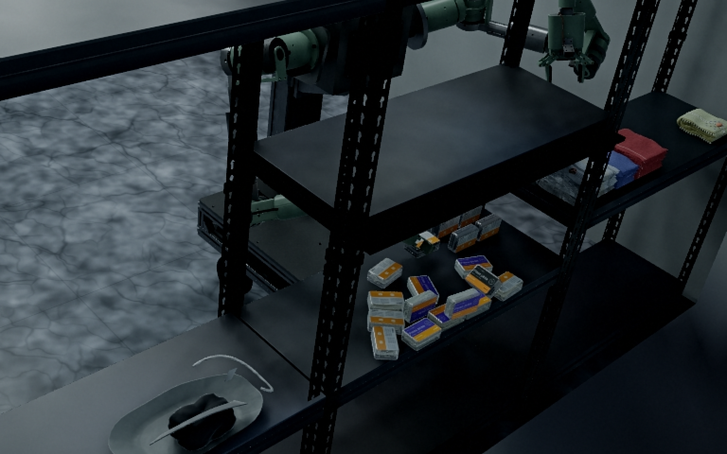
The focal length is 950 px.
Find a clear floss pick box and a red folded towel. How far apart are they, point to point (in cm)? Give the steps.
Clear floss pick box: at (416, 306), depth ≈ 231.4 cm
Red folded towel: at (634, 148), depth ≈ 277.9 cm
Offset across the image ≈ 78.7 cm
Depth offset = 277.9 - 231.4 = 46.5 cm
Distance = √(offset across the image² + depth offset²) = √(78.7² + 46.5²) = 91.4 cm
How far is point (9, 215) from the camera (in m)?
3.44
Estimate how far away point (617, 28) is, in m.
3.44
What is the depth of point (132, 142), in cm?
397.4
